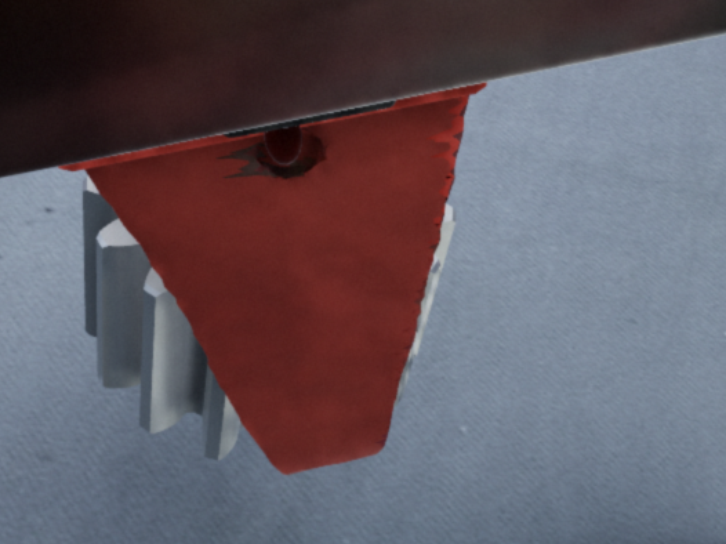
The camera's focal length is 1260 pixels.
Q: Tell me: pixel x=369, y=91 or pixel x=498, y=116, which is nearer the camera?
A: pixel x=369, y=91
Q: Guess how far pixel x=554, y=95 is from the lens. Report lengths in mm. Number only.
A: 298
Q: Looking at this photo, would you say pixel x=17, y=351 is nearer to the camera than pixel x=516, y=53?
A: No.
Q: Please report the distance between the lens and pixel x=478, y=384. Report lengths in mm. Number only.
A: 237
Q: Along the viewing direction, how far away is pixel x=443, y=330 (mm)? Number only.
A: 245
Q: Give an estimate of the distance between pixel x=554, y=95 and pixel x=17, y=351. Report lengths in mm. Number only.
A: 140
Q: What's the length of the vector from pixel x=516, y=53 to pixel x=498, y=116 (mm)? Number only.
A: 232
